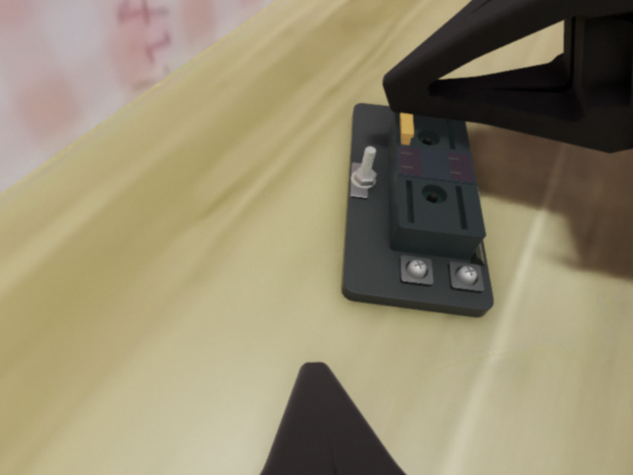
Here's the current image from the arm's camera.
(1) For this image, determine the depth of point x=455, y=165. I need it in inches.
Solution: 6.2 in
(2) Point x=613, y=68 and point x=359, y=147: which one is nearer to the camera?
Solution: point x=613, y=68
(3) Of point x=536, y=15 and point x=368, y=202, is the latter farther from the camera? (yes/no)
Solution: yes
